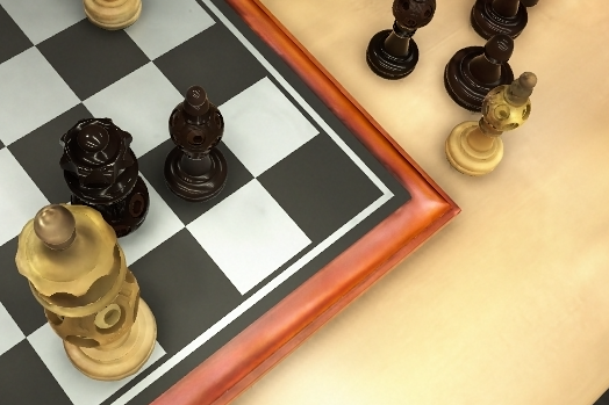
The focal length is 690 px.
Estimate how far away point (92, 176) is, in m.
0.240
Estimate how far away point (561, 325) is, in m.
0.321
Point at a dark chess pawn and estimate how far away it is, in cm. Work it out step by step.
Position in the image: (472, 64)
Edge pixels: (452, 98), (512, 40)
Span in the image = sqrt((512 - 452)^2 + (98 - 40)^2) = 83 px
Real span: about 4.2 cm
Depth = focal length * real span / span in the image = 690 * 4.2 / 83 = 34.9 cm
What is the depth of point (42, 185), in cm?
30.2
